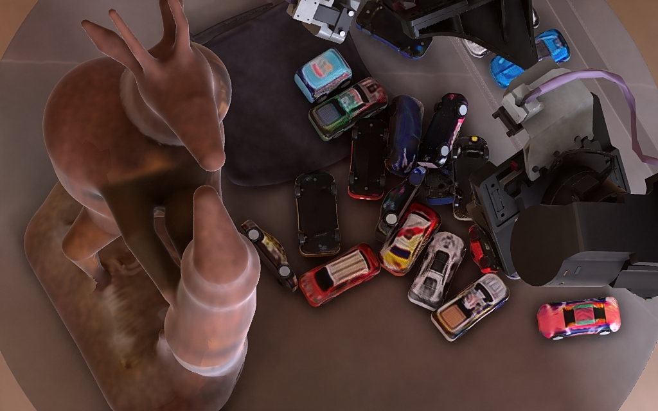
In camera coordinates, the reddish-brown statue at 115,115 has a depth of 5.6 ft.
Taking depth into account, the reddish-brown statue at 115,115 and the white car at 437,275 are 1.3 ft apart.
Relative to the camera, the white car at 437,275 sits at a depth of 6.6 ft.
